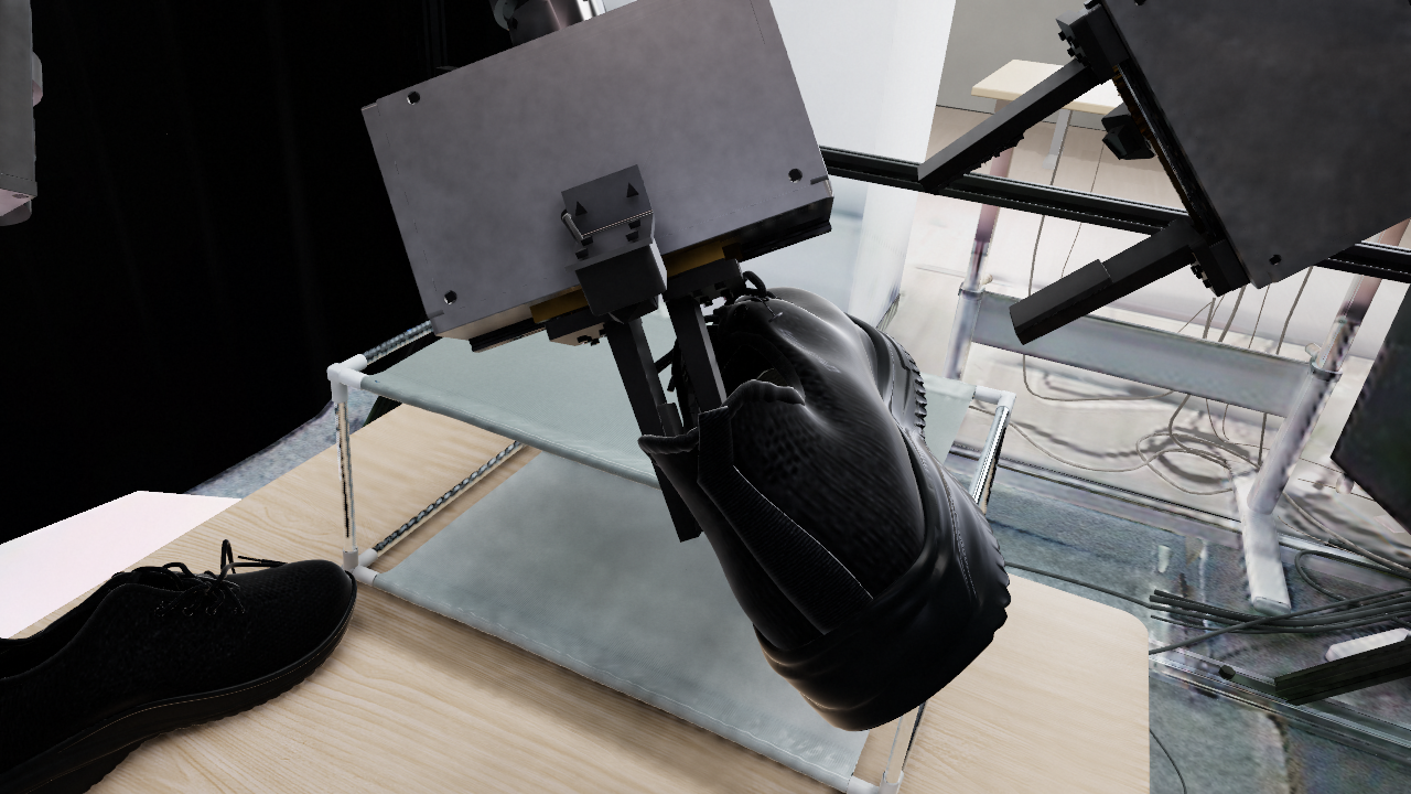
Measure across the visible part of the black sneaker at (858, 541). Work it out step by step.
Physical size ≈ 16.1 cm
Opposite edges: (719, 307), (944, 686)
Size in the image = √((944 − 719)² + (686 − 307)²) = 441 px
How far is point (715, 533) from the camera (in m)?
0.264
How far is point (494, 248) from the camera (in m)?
0.294
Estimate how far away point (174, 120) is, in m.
1.527
